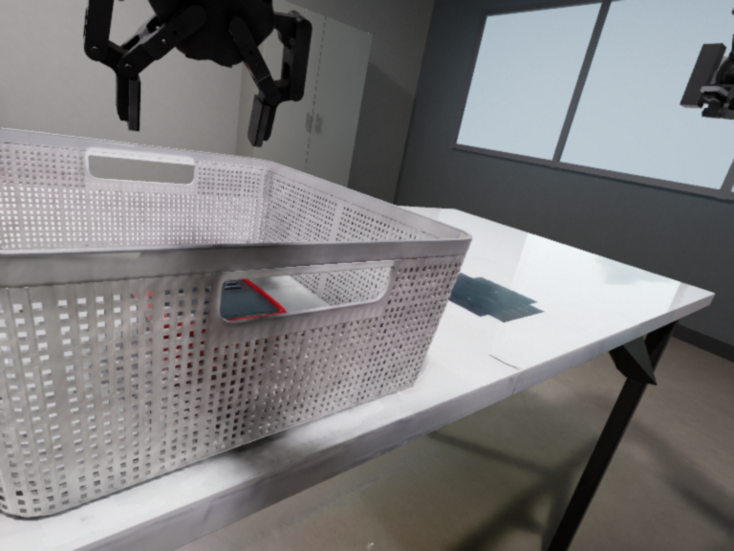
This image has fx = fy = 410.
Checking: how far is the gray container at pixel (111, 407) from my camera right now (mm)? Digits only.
180

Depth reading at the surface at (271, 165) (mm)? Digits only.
541

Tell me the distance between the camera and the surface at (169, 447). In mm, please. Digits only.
210

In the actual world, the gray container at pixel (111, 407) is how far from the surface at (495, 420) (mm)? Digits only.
1641

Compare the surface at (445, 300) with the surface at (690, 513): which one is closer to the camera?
surface at (445, 300)

